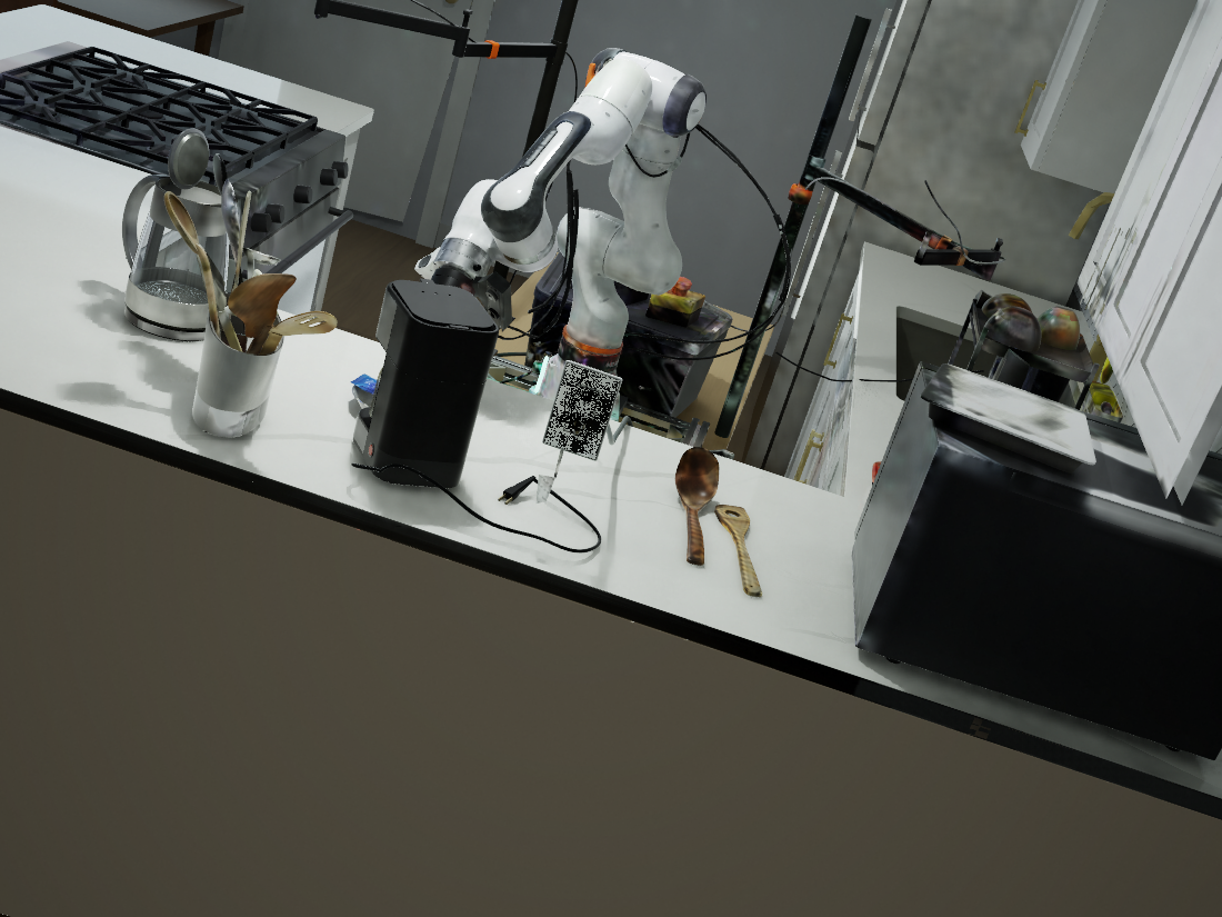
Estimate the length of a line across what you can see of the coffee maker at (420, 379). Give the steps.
Real size ≈ 14.8 cm
Edge pixels: (382, 369), (482, 395)
Size in pixels = √((482 − 382)² + (395 − 369)²) = 103 px
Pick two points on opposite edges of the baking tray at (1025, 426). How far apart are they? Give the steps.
Real size ≈ 23.7 cm
Edge pixels: (927, 384), (1092, 449)
Size in pixels = √((1092 − 927)² + (449 − 384)²) = 177 px
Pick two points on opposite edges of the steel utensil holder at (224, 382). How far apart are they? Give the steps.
Real size ≈ 10.5 cm
Edge pixels: (199, 370), (271, 384)
Size in pixels = √((271 − 199)² + (384 − 370)²) = 73 px
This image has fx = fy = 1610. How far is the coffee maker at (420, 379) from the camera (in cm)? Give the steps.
Distance = focal length × real size / size in pixels = 1610 × 14.8 / 103 = 231.3 cm
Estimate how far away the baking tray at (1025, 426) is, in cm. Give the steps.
Distance = focal length × real size / size in pixels = 1610 × 23.7 / 177 = 215.6 cm
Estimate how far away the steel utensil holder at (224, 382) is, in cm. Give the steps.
Distance = focal length × real size / size in pixels = 1610 × 10.5 / 73 = 231.6 cm
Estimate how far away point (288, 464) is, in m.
2.29
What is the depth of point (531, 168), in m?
2.57
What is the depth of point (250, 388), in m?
2.28
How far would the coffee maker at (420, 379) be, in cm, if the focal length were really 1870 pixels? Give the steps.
Distance = focal length × real size / size in pixels = 1870 × 14.8 / 103 = 268.7 cm
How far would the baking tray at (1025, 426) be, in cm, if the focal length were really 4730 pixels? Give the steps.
Distance = focal length × real size / size in pixels = 4730 × 23.7 / 177 = 633.3 cm
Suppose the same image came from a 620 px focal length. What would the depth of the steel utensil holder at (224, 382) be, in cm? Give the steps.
Distance = focal length × real size / size in pixels = 620 × 10.5 / 73 = 89.2 cm
